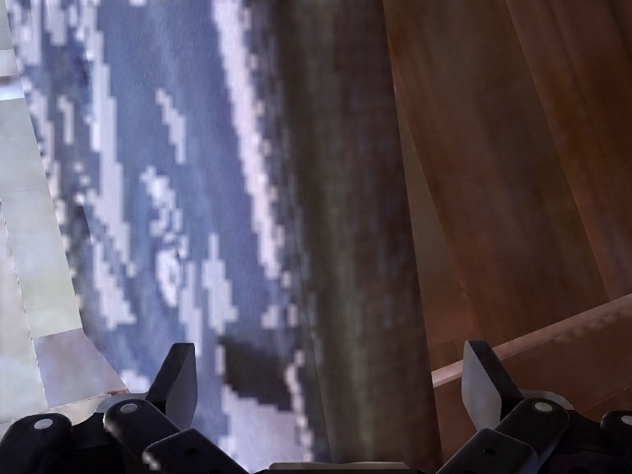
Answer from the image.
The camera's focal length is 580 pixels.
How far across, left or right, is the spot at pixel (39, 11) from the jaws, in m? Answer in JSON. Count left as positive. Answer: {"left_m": 0.169}
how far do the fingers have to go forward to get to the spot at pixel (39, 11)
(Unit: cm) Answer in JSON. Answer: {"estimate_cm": 18.7}
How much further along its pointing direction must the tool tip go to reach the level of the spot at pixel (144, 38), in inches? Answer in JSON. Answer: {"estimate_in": 0.7}
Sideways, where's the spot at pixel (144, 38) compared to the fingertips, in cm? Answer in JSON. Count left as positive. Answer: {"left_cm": 6.1}
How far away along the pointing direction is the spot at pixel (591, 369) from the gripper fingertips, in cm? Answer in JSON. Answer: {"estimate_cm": 5.1}
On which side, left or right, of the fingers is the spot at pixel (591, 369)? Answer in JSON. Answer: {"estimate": "right"}
